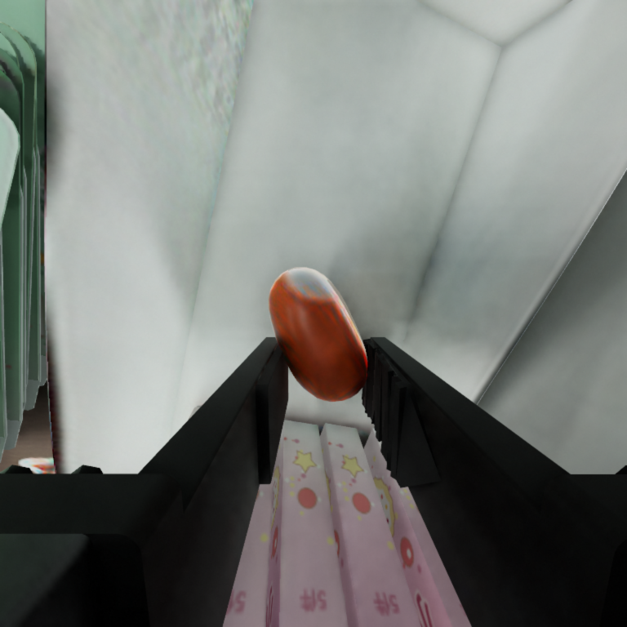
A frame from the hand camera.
[request] From where this photo was taken, how far away is the orange trinket at <310, 311>?
[reply] About 0.076 metres
[request] I'd like the distance from the camera to pixel <306, 167>.
[reply] About 0.102 metres
[request] Depth check: is pixel <243, 56> in front of pixel <547, 467> from the camera's point of view?
[reply] No
[request] Check whether the distance from the camera to pixel <80, 322> is below 0.04 metres.
[reply] No
